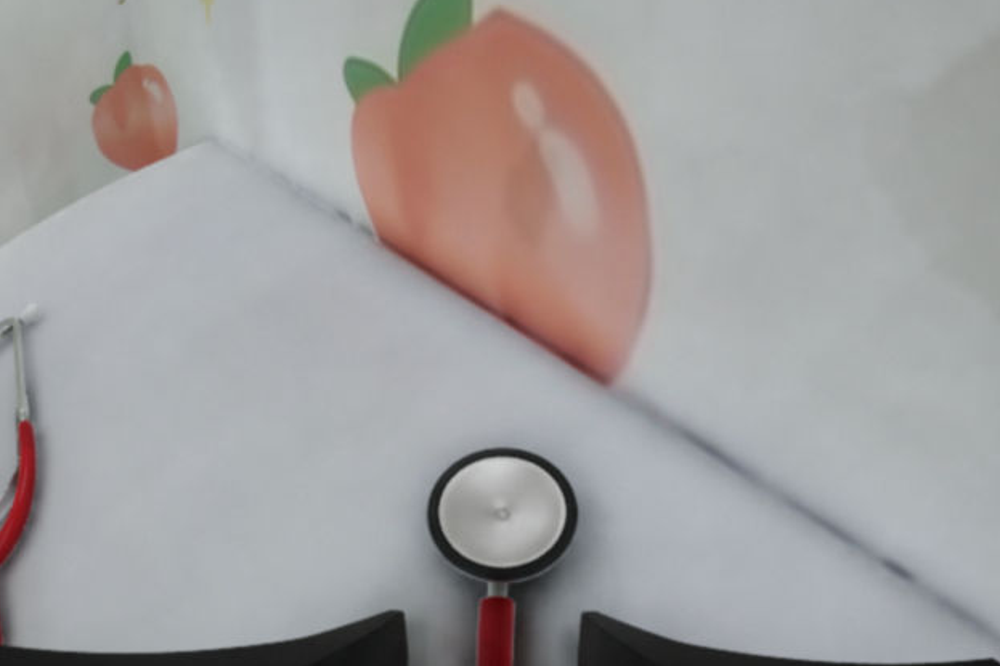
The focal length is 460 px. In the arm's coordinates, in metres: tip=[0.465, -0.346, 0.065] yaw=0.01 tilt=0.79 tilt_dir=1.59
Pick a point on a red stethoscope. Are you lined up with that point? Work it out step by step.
Red stethoscope: at (18, 503)
Going straight down, the gripper lands at: (493, 645)
Offset right in the picture ≈ -0.174 m
Offset up in the picture ≈ 0.008 m
Picture right, in the arm's axes = (cos(yaw), sin(yaw)) = (cos(0.01), sin(0.01)) = (1.000, 0.010)
Picture up, in the arm's axes = (-sin(yaw), cos(yaw)) = (-0.010, 1.000)
Move = offset right · picture right + offset up · picture up = -0.174 · (1.000, 0.010) + 0.008 · (-0.010, 1.000) = (-0.174, 0.006) m
New position = tip + move = (0.465, -0.346) + (-0.174, 0.006) = (0.291, -0.340) m
Length of the move = √((-0.174)² + 0.006²) = 0.174 m
Lined up (within 0.02 m)? 0.174 ≥ 0.02, so no
